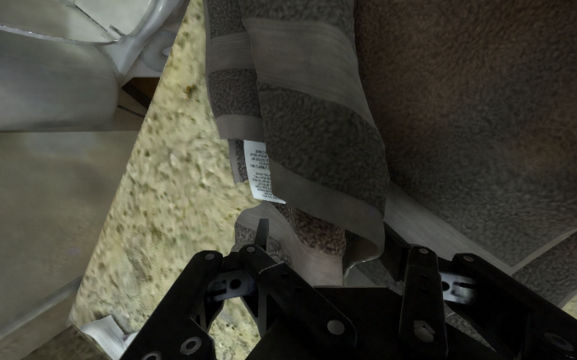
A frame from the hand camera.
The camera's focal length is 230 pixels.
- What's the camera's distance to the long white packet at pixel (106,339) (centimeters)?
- 32.8 centimeters.
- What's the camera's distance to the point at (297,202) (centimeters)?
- 11.8 centimeters.
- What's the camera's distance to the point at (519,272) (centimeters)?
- 15.9 centimeters.
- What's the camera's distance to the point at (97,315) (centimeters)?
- 34.3 centimeters.
